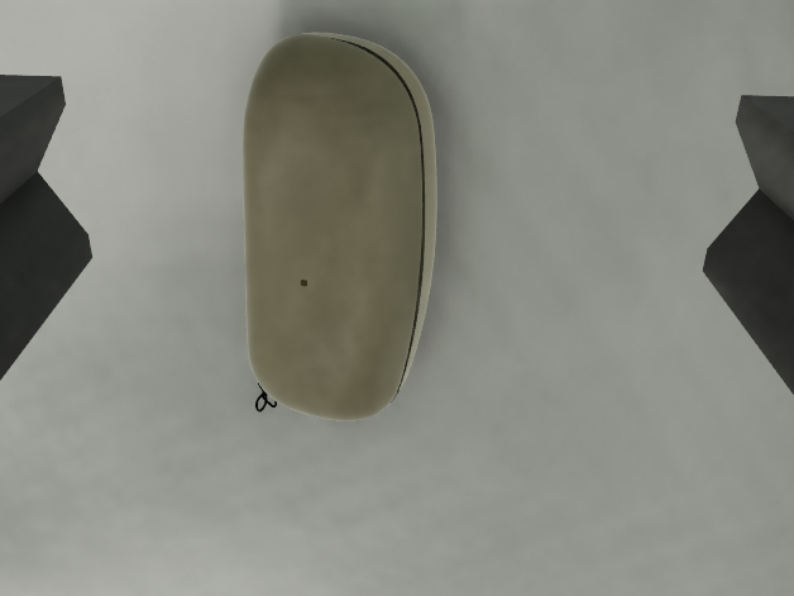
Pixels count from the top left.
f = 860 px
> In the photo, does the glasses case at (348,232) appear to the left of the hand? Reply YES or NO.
YES
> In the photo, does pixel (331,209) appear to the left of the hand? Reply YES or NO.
YES
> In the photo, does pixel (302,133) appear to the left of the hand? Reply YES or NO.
YES
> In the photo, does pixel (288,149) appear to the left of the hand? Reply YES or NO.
YES
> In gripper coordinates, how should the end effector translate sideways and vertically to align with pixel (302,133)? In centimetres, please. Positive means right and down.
-3.5, 5.5
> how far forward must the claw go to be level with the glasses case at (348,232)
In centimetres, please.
19.3
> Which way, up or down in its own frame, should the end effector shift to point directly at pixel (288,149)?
down
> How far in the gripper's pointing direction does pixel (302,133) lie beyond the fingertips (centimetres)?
20.4
